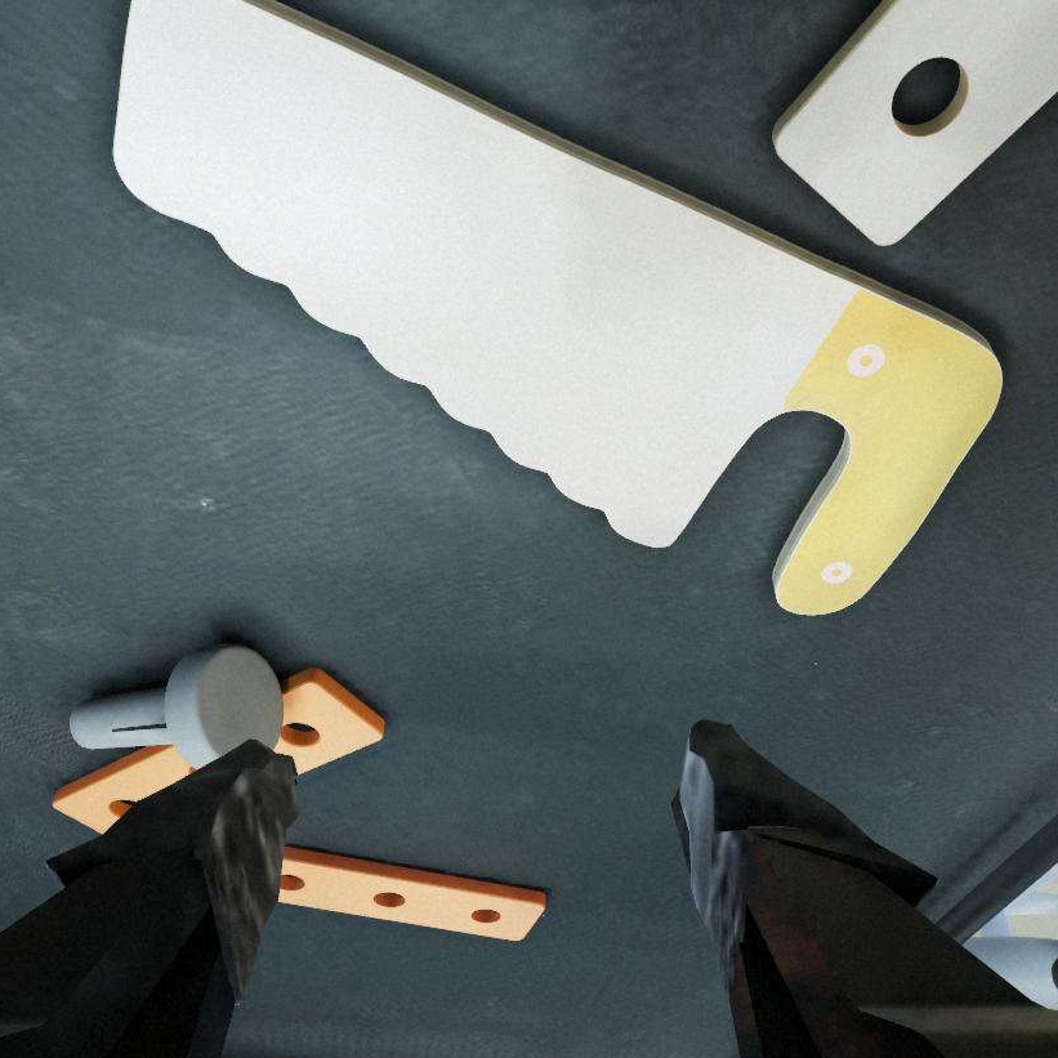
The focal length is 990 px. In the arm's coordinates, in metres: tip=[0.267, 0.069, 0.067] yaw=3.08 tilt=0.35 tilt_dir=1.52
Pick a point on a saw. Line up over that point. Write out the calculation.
Saw: at (434, 244)
Where the gripper would land: (502, 388)
Error right in the image ≈ -0.011 m
Error up in the image ≈ 0.028 m
Image right, in the arm's axes = (cos(yaw), sin(yaw)) = (cos(3.08), sin(3.08)) = (-0.998, 0.062)
Image up, in the arm's axes = (-sin(yaw), cos(yaw)) = (-0.062, -0.998)
Move = error right × image right + error up × image up = -0.011 × (-0.998, 0.062) + 0.028 × (-0.062, -0.998) = (0.009, -0.029) m
Goal = tip + move = (0.267, 0.069) + (0.009, -0.029) = (0.276, 0.040) m
Length of the move = √(0.009² + (-0.029)²) = 0.030 m
Lined up to begin with (within 0.02 m)? 0.030 ≥ 0.02, so no
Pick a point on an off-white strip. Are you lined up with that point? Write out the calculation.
Off-white strip: at (874, 159)
Where the gripper would land: (502, 388)
Error right in the image ≈ 0.061 m
Error up in the image ≈ 0.043 m
Image right, in the arm's axes = (cos(yaw), sin(yaw)) = (cos(3.08), sin(3.08)) = (-0.998, 0.062)
Image up, in the arm's axes = (-sin(yaw), cos(yaw)) = (-0.062, -0.998)
Move = error right × image right + error up × image up = 0.061 × (-0.998, 0.062) + 0.043 × (-0.062, -0.998) = (-0.064, -0.039) m
Goal = tip + move = (0.267, 0.069) + (-0.064, -0.039) = (0.203, 0.030) m
Length of the move = √((-0.064)² + (-0.039)²) = 0.075 m
Lined up (within 0.02 m)? 0.075 ≥ 0.02, so no
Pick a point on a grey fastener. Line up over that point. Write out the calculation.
Grey fastener: at (242, 690)
Where the gripper would land: (502, 388)
Error right in the image ≈ -0.068 m
Error up in the image ≈ -0.083 m
Image right, in the arm's axes = (cos(yaw), sin(yaw)) = (cos(3.08), sin(3.08)) = (-0.998, 0.062)
Image up, in the arm's axes = (-sin(yaw), cos(yaw)) = (-0.062, -0.998)
Move = error right × image right + error up × image up = -0.068 × (-0.998, 0.062) + (-0.083) × (-0.062, -0.998) = (0.073, 0.079) m
Goal = tip + move = (0.267, 0.069) + (0.073, 0.079) = (0.340, 0.148) m
Length of the move = √(0.073² + 0.079²) = 0.108 m
Lined up to begin with (within 0.02 m)? 0.108 ≥ 0.02, so no
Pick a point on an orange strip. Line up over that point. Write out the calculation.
Orange strip: at (436, 907)
Where the gripper would land: (502, 388)
Error right in the image ≈ -0.030 m
Error up in the image ≈ -0.217 m
Image right, in the arm's axes = (cos(yaw), sin(yaw)) = (cos(3.08), sin(3.08)) = (-0.998, 0.062)
Image up, in the arm's axes = (-sin(yaw), cos(yaw)) = (-0.062, -0.998)
Move = error right × image right + error up × image up = -0.030 × (-0.998, 0.062) + (-0.217) × (-0.062, -0.998) = (0.043, 0.215) m
Goal = tip + move = (0.267, 0.069) + (0.043, 0.215) = (0.310, 0.284) m
Length of the move = √(0.043² + 0.215²) = 0.219 m
Lined up to begin with (within 0.02 m)? 0.219 ≥ 0.02, so no
